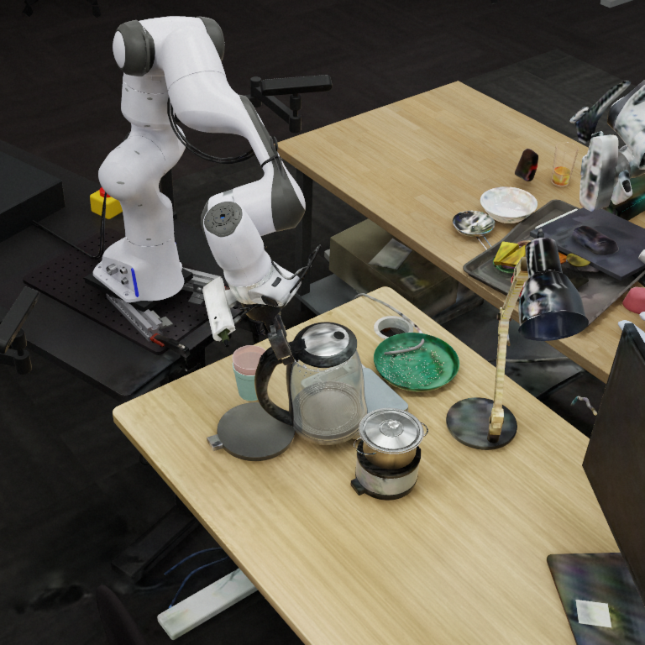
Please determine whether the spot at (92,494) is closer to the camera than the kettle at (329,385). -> no
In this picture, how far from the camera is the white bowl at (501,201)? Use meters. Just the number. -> 3.0
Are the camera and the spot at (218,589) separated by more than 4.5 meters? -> no
